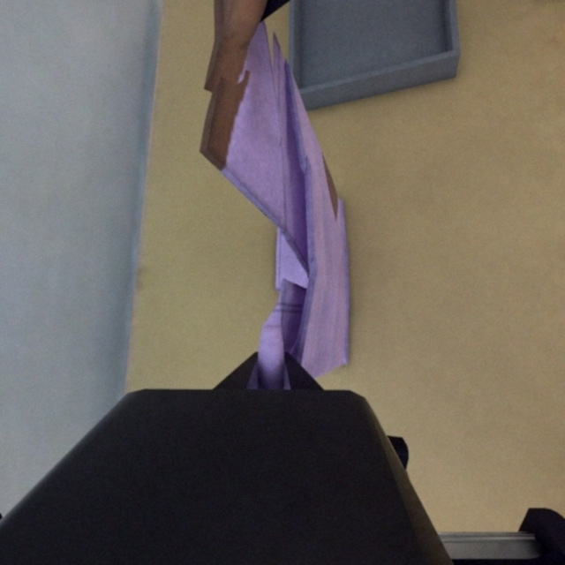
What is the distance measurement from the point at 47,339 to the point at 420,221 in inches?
20.62

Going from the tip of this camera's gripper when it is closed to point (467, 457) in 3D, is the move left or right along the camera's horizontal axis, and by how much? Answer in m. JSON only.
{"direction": "right", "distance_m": 0.213}

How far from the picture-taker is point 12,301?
0.406m

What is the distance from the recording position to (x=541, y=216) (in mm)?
379

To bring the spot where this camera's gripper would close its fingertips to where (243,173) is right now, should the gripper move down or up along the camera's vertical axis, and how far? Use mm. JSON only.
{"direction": "up", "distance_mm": 93}

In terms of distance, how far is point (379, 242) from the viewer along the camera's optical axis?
43.7 cm

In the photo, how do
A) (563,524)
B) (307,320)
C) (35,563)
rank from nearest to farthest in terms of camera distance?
(35,563) < (563,524) < (307,320)

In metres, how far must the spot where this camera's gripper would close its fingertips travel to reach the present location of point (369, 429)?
0.137

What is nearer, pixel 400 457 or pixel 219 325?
pixel 400 457

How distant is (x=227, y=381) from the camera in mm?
132

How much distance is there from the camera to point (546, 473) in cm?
34.0

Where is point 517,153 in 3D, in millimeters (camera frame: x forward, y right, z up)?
(398, 287, 158)

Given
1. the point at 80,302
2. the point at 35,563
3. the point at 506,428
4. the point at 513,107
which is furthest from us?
the point at 80,302

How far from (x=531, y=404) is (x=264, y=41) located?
424mm

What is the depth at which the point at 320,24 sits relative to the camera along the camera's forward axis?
0.520 m

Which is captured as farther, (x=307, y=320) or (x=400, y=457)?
(x=307, y=320)

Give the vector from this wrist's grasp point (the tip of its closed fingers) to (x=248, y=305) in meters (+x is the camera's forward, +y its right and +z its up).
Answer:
(0.318, -0.045, 0.006)

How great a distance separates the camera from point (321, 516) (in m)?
0.025

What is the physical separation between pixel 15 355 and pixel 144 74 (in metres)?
0.561

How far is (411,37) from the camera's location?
18.28 inches

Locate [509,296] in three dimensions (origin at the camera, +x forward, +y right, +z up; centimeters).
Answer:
(37.7, 26.2, -1.6)

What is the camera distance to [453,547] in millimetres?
87

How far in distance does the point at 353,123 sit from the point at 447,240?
0.718ft

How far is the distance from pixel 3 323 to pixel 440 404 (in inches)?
20.93

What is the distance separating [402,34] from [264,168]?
453 mm

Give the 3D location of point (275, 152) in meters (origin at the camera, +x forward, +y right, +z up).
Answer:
(0.191, -0.004, 0.076)

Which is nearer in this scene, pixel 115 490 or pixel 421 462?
pixel 115 490
